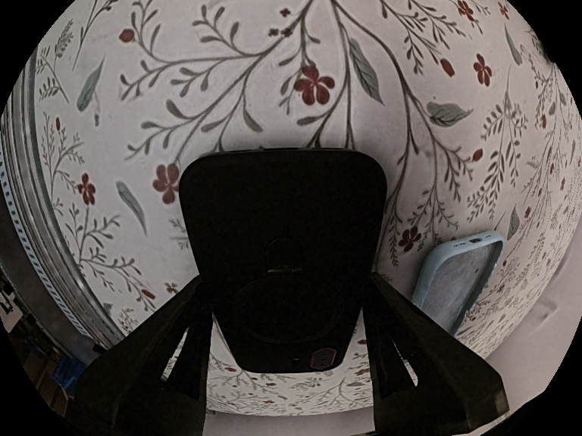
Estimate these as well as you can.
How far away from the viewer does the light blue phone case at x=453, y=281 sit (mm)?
116 mm or so.

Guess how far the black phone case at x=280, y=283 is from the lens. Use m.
Looks like 0.085 m.

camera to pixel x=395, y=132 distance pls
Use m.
Looks like 0.076 m.

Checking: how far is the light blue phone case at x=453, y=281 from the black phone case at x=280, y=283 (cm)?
12.6 cm

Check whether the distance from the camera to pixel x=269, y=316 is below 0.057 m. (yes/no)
no

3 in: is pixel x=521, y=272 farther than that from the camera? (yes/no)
yes

